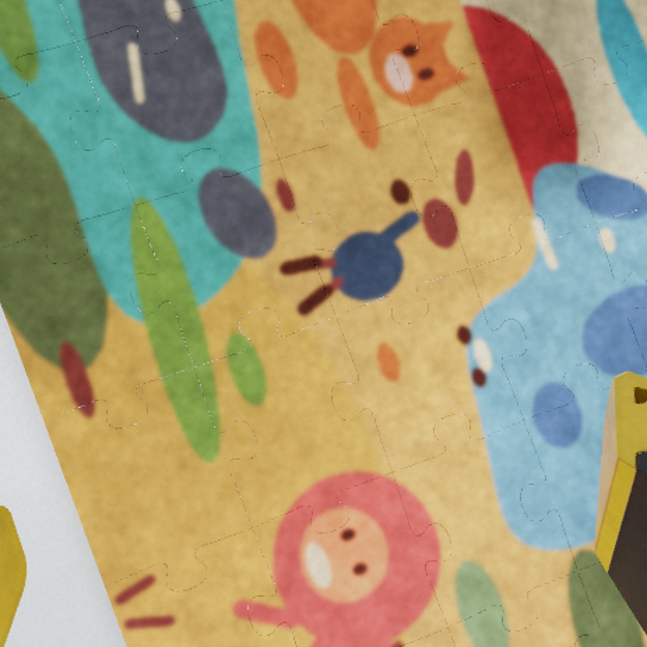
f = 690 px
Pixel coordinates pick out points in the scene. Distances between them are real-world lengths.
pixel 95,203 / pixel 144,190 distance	1.5 cm
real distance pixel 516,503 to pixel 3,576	16.6 cm
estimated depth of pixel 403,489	21.3 cm
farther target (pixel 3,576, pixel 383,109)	pixel 383,109
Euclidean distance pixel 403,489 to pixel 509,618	5.4 cm
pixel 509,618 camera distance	21.5 cm
